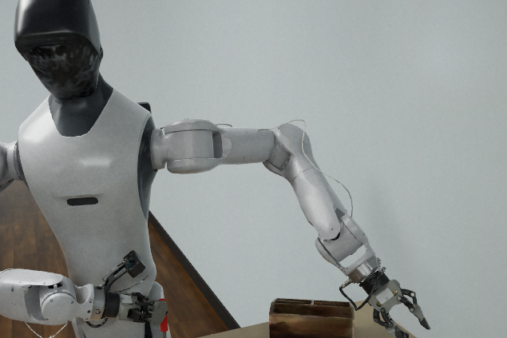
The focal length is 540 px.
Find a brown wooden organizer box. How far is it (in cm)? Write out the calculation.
Pixel: (327, 334)
Edges: (269, 328), (354, 332)
Size in pixels = √((354 − 269)² + (332 − 328)²) = 85 px
Physical size ≈ 19.5 cm
Depth = focal length × physical size ÷ size in pixels = 540 × 19.5 ÷ 85 = 123.9 cm
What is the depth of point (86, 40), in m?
1.065
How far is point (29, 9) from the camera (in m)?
1.039
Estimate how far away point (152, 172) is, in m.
1.263
